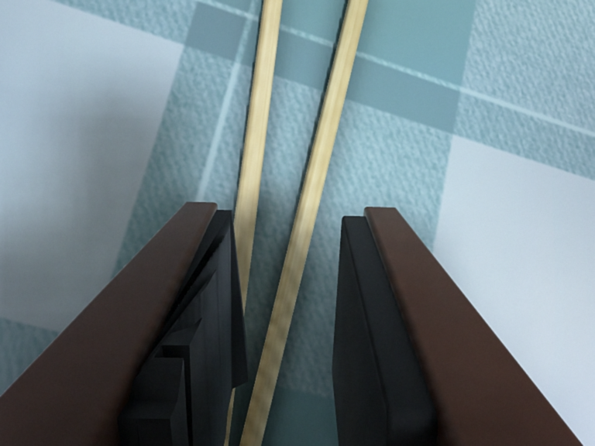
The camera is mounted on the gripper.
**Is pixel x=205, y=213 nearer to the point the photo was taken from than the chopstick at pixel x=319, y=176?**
yep

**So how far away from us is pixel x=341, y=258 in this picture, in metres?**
It's roughly 0.060 metres from the lens.

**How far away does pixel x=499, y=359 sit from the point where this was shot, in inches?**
About 1.3 inches from the camera.

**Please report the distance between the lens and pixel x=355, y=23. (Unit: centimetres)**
It's about 12.0 centimetres away.

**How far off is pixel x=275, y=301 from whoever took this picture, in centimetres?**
It's 10.8 centimetres away.

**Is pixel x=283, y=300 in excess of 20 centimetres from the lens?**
nope

